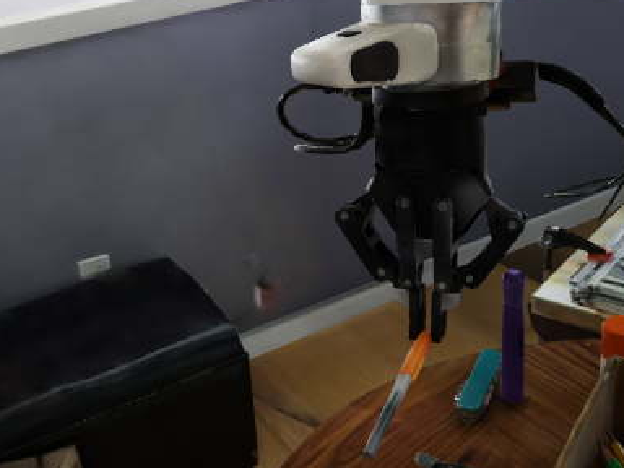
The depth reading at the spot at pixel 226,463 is 6 ft.
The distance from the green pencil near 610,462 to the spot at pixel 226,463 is 5 ft.
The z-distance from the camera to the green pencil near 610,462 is 2 ft.
